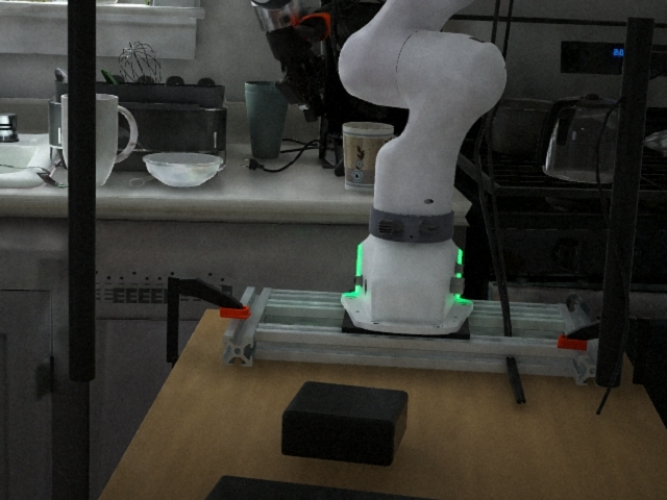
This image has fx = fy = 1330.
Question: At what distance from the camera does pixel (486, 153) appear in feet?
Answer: ~8.4 ft

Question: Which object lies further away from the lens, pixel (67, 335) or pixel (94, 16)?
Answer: pixel (67, 335)

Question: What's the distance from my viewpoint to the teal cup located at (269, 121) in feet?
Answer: ~8.5 ft

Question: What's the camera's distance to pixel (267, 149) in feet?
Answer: ~8.5 ft

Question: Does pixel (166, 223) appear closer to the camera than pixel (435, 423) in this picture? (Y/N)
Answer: N

